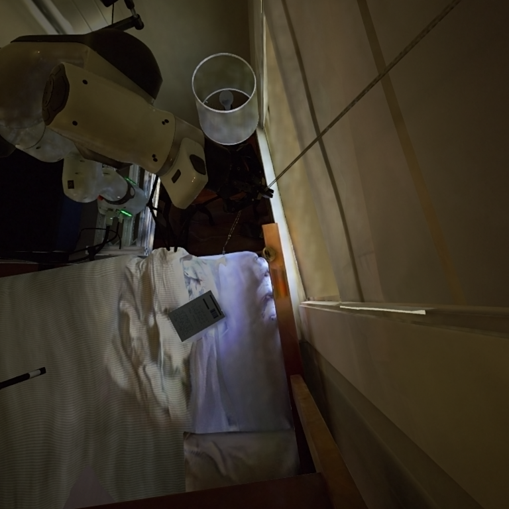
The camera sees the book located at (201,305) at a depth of 1.073 m.
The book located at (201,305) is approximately 0.126 m in width.
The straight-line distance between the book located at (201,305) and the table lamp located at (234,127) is 0.769 m.
